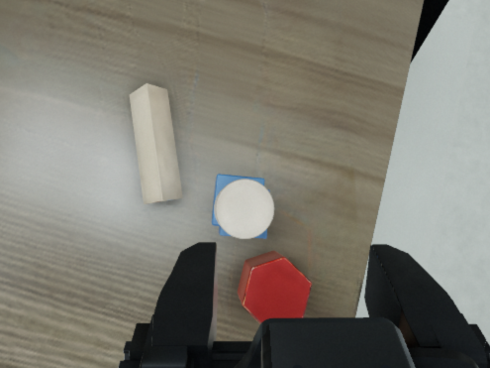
Operator: Gripper-frame vertical error to point 37,21? A rough figure will do. Write numbers in words.
Robot: up by six centimetres
Operator: I need to line up with the wooden triangular prism @ 153,155. How far sideways? A rough figure will do. Write numbers in words.
Robot: left by seven centimetres
Operator: fingertips to the short wooden cylinder @ 245,217 under 12 centimetres? True or false?
Robot: true
Operator: How much reach is still needed along the approach axis to get level with the wooden triangular prism @ 153,155? A rough figure will do. Write numbers in words.
Robot: thirteen centimetres
Operator: how far do the fingers have to go forward to get to point 37,21
A rough figure will do. Write numbers in words.
Robot: nineteen centimetres
Operator: Estimate the left/right move needed to align the gripper with point 37,21. A rough figure will do. Write numbers in words.
Robot: left by sixteen centimetres
